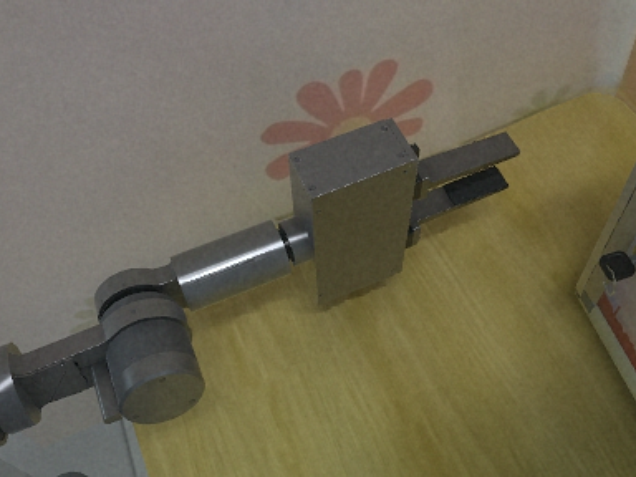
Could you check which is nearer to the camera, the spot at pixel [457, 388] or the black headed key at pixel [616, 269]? The black headed key at pixel [616, 269].
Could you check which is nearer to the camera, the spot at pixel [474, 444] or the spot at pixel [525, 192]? The spot at pixel [474, 444].
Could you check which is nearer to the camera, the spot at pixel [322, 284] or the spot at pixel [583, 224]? The spot at pixel [322, 284].
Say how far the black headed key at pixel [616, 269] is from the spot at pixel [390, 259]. 18.1 cm.
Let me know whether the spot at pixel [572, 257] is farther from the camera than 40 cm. Yes.
